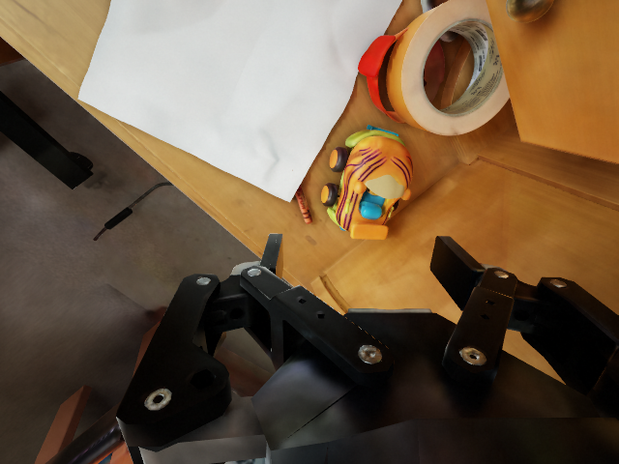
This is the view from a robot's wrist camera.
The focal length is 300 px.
* **front-most of the orange crayon at pixel 304,211, the orange toy car at pixel 384,169:** The orange toy car
* **closer one (the spot at pixel 418,457, the spot at pixel 101,12):** The spot at pixel 418,457
* **the tape roll at pixel 419,110 camera distance:** 0.29 meters
* **range the tape roll at pixel 419,110 to the spot at pixel 52,97:** 1.01 meters
* **the orange toy car at pixel 384,169 ↔ the orange crayon at pixel 304,211 distance:** 0.11 meters
